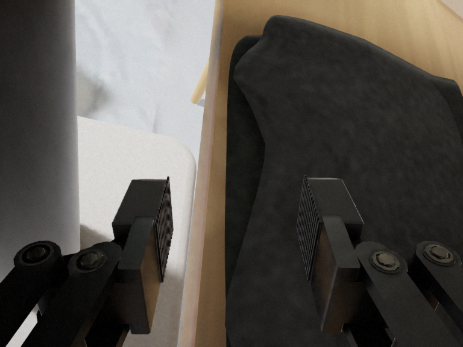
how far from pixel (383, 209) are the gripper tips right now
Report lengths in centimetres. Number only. 7.1
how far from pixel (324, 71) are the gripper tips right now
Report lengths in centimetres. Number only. 8.9
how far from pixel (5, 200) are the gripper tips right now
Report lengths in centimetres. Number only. 15.3
